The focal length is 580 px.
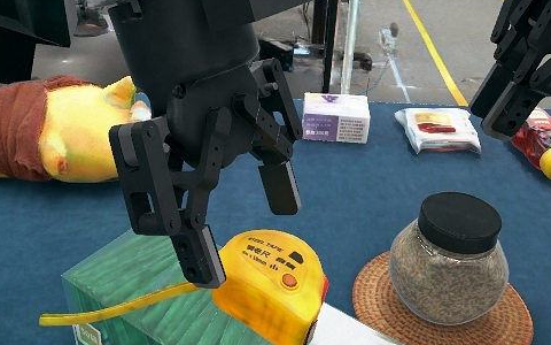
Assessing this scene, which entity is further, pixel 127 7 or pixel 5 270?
pixel 5 270

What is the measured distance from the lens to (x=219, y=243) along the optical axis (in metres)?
0.59

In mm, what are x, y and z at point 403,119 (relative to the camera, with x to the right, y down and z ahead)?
(177, -74, 799)

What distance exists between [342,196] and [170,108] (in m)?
0.39

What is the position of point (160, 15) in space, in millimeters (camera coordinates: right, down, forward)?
(-57, -78, 289)

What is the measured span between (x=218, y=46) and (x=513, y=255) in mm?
423

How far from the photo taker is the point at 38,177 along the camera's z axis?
24.41 inches

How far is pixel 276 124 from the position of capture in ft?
1.21

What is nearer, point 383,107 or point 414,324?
point 414,324

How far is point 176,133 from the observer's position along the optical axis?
307 millimetres

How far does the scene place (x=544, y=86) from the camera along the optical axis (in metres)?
0.33

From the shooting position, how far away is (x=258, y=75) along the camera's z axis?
0.38 meters

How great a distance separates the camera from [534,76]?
1.108ft

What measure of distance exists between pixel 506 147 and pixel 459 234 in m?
0.37

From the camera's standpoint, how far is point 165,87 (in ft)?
0.99

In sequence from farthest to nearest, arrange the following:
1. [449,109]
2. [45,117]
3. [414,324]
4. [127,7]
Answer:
1. [449,109]
2. [45,117]
3. [414,324]
4. [127,7]

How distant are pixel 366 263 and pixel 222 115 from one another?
0.30 metres
